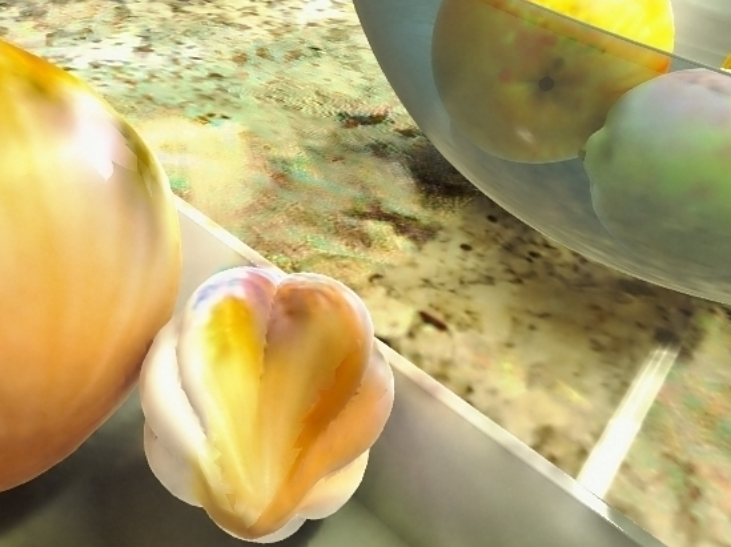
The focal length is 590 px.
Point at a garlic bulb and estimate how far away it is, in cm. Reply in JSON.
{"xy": [225, 429], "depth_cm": 9.2}
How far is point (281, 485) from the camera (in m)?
0.089
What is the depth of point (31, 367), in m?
0.092
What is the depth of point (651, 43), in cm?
18.6
